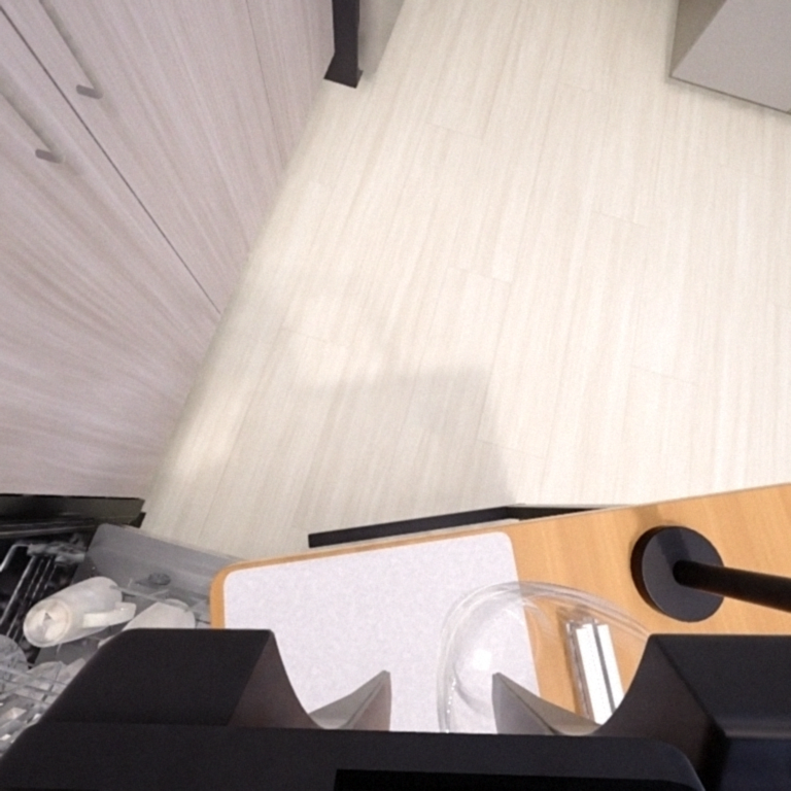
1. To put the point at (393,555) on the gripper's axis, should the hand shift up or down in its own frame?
down
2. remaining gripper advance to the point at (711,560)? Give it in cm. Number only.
12.7
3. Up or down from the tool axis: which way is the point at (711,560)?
down
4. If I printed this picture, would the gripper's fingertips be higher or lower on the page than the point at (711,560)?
lower
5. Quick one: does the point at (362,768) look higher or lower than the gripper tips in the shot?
lower
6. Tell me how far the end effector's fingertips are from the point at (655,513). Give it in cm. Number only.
21.2
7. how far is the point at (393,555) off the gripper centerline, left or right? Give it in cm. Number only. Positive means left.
2.3
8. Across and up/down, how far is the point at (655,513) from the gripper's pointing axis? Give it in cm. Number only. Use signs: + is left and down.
[-14.9, 2.7]
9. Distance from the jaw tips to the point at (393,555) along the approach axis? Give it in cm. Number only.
11.5
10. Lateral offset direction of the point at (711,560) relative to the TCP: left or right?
right
